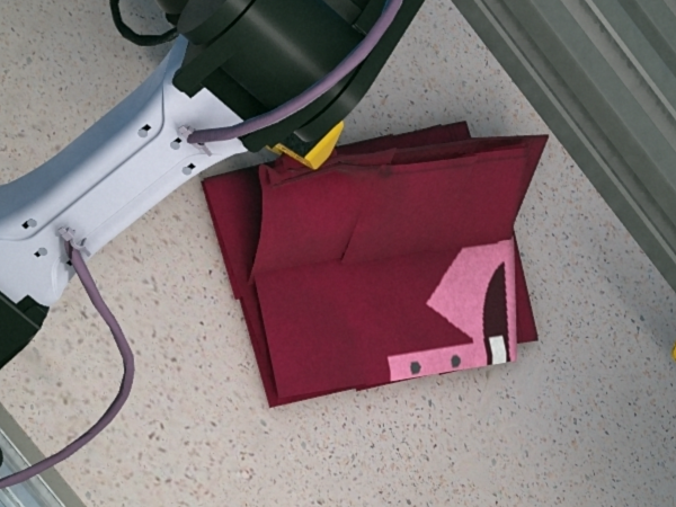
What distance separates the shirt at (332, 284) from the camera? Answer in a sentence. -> Relative to the camera, the shirt at (332, 284) sits at a depth of 2.19m.
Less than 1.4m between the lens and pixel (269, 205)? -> no
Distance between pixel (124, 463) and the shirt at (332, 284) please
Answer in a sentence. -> Pixel (124, 463) and the shirt at (332, 284) sit about 0.20m from each other.
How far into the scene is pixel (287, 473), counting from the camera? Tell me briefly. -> Pixel (287, 473) appears at a camera distance of 2.15m.
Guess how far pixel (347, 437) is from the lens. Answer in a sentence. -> The distance from the camera to pixel (347, 437) comes out to 2.19m.
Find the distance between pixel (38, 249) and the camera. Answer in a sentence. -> From where the picture was taken, pixel (38, 249) is about 1.83m away.
